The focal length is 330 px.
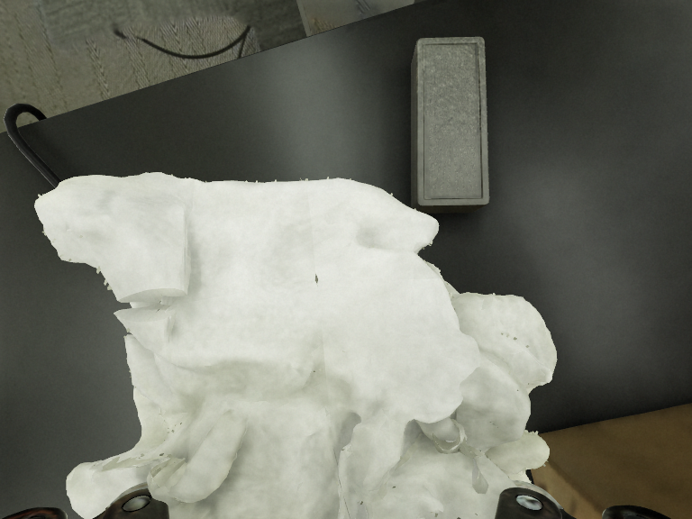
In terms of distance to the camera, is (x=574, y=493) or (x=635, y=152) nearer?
(x=574, y=493)

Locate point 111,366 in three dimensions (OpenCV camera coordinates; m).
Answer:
(-0.182, 0.083, 0.256)

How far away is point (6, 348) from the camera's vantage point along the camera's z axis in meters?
0.259

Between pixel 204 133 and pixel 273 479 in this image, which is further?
pixel 204 133

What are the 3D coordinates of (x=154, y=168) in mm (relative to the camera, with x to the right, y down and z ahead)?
(-156, -74, 269)

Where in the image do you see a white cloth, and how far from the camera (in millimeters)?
[333, 416], 90 millimeters

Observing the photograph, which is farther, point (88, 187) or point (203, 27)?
point (203, 27)

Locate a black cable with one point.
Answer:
(30,155)

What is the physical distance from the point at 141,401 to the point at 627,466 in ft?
0.852

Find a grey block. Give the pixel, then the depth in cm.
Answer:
(459, 104), 23.6 cm

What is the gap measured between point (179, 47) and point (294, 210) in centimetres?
125.1

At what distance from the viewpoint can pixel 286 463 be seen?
8.3cm

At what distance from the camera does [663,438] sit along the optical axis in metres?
0.210

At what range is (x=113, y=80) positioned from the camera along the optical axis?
1043 mm

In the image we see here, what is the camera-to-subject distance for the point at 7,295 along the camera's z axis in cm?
26.2

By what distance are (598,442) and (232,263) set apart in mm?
261

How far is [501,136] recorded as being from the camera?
0.265m

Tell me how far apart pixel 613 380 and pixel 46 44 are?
1620 millimetres

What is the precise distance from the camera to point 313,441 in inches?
3.44

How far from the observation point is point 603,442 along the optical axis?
0.217 m
